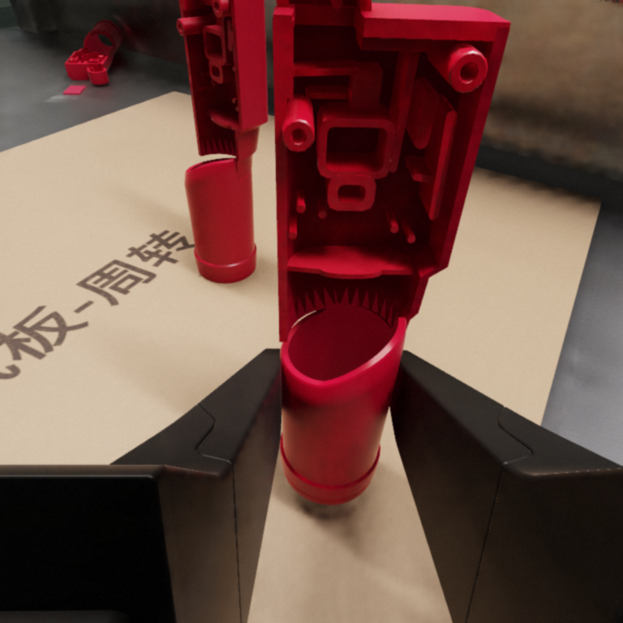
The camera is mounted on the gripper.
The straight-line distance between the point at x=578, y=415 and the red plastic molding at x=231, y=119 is 16.1 centimetres.
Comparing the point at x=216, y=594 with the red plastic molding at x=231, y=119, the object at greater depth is the red plastic molding at x=231, y=119.
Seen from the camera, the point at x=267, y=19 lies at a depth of 37.1 centimetres.
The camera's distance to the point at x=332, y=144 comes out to 8.1 centimetres.
